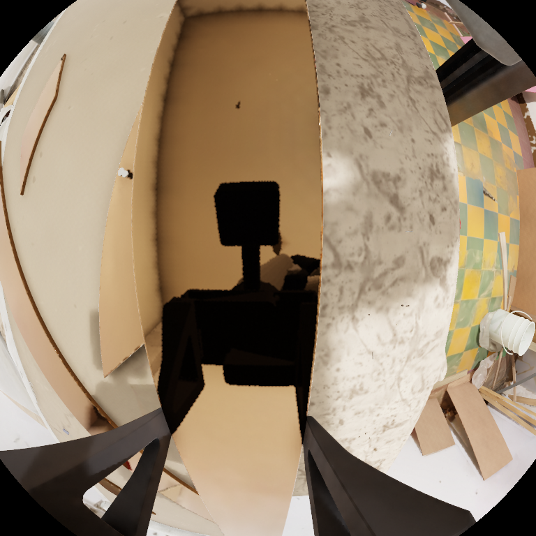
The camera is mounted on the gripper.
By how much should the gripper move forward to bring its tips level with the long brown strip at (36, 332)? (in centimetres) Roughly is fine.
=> Around 5 cm forward.
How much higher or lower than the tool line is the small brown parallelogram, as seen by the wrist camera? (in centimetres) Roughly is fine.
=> Target offset 13 cm up.
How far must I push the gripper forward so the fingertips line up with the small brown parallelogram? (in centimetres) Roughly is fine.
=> Roughly 5 cm ahead of the tips.
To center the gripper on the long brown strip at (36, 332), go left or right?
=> Going by the photo, left.
